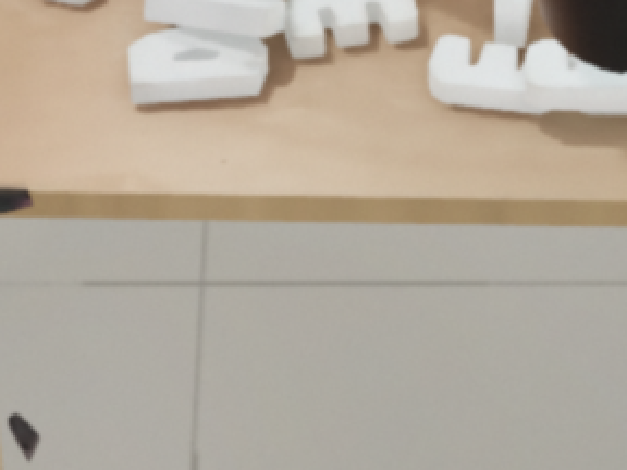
Work out how far the surface at [188, 92] is from the camera's viewpoint. Tell me briefly.
3.09 m, roughly.
The surface at [164, 14] from the surface at [514, 72], distance? Answer in a sentence.
My estimate is 0.18 m.
How far back from the lens is the surface at [510, 27]? Tell me briefly.
Around 3.10 m.
